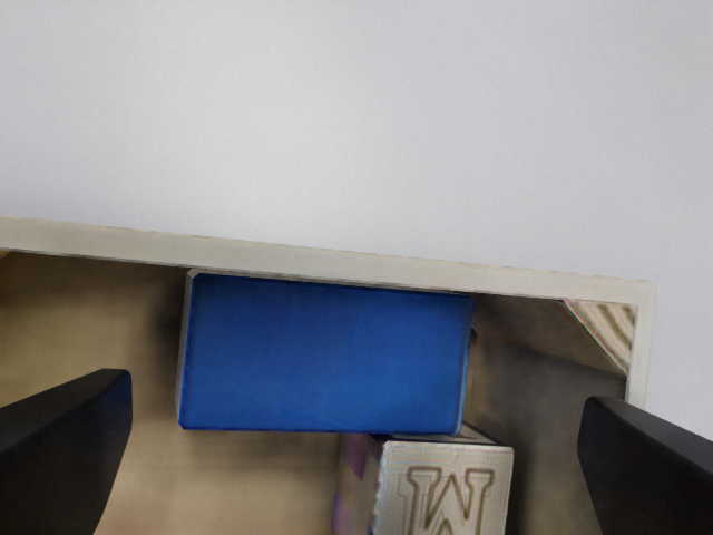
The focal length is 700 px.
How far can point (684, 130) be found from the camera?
0.20m

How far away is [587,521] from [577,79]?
0.11 m

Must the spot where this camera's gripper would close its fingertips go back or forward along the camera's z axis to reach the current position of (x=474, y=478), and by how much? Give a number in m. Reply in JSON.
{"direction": "forward", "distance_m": 0.033}

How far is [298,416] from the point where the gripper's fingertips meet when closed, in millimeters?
28

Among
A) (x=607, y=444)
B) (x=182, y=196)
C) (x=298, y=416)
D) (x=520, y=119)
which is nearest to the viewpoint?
(x=607, y=444)

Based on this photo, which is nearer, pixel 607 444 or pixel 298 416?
pixel 607 444

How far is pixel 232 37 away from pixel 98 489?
0.348 ft

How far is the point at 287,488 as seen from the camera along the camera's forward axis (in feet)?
0.53

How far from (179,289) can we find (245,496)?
0.05 m

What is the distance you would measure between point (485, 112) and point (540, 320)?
0.07 meters

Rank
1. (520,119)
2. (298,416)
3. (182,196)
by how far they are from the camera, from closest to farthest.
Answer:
(298,416), (182,196), (520,119)

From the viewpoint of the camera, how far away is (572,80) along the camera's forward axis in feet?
0.61

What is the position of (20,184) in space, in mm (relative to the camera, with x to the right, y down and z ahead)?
(-72, -18, 149)

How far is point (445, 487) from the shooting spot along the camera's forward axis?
142mm

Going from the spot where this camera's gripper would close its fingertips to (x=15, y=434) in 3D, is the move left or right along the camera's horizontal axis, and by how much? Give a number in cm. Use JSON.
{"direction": "left", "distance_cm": 3.8}

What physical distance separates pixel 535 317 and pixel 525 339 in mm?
17

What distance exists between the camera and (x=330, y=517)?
16.6cm

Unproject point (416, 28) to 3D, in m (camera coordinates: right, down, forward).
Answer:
(0.015, -0.059, 0.173)

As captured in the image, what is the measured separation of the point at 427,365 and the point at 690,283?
0.10 metres

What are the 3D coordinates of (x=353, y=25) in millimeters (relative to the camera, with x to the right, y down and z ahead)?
(-1, -59, 168)

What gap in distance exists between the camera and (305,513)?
16.4cm

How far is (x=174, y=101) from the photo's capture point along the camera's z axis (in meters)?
0.16

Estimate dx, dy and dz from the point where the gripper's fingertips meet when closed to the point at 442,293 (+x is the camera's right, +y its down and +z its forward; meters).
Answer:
(0.017, -0.018, 0.033)

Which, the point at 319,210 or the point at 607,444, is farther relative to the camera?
the point at 319,210

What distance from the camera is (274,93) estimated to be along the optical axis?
163 mm

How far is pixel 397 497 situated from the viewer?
139mm

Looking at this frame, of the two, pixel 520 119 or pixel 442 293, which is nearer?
pixel 442 293
